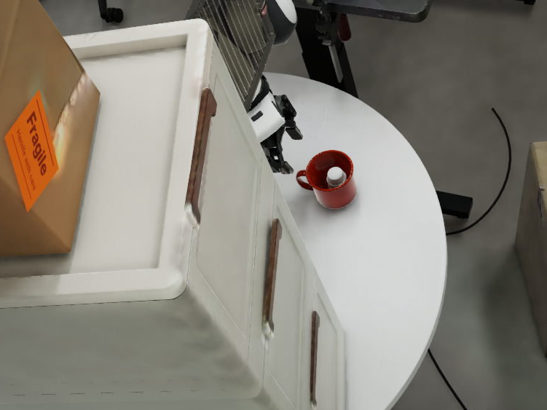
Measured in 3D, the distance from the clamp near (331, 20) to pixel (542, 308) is 3 feet.
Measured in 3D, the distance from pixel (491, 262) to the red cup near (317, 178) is 3 feet.
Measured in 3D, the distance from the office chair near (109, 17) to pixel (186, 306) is 8 feet.
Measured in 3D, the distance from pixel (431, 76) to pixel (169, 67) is 6 feet.
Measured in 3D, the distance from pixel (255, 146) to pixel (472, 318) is 5 feet.
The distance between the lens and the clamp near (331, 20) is 6 feet.
